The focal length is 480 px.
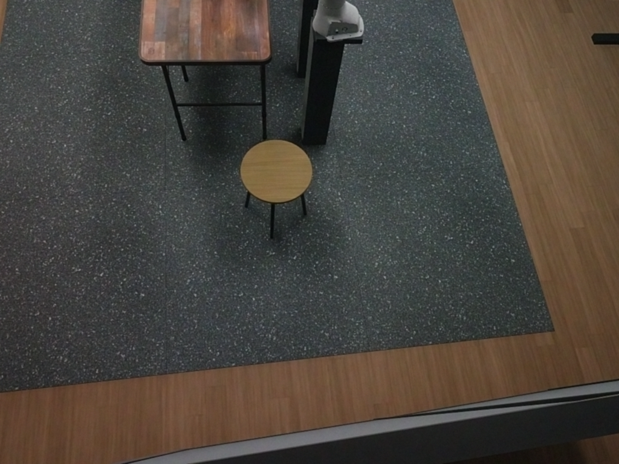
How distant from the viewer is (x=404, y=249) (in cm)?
263.2

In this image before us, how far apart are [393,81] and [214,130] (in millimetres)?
1190

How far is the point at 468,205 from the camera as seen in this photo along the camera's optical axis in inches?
108.97

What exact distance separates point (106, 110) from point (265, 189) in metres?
1.292

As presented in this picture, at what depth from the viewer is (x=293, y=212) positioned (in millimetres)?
2667

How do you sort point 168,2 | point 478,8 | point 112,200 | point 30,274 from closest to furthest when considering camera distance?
point 168,2 → point 30,274 → point 112,200 → point 478,8

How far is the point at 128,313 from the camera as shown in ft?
7.840

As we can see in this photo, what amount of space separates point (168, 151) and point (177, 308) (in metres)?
0.927

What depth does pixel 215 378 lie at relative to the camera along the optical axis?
230.5cm

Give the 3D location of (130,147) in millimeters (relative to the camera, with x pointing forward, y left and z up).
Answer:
(2752, 1033, 490)

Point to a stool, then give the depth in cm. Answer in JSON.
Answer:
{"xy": [278, 162], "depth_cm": 227.4}

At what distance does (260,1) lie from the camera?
2311 mm

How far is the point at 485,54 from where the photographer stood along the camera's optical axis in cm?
322.6

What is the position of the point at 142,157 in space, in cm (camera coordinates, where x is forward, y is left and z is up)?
(273.3, 95.3, 42.7)

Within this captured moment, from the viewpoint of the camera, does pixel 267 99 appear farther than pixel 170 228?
Yes

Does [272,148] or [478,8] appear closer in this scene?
[272,148]

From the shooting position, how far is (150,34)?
218.4cm

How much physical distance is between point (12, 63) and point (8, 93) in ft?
0.746
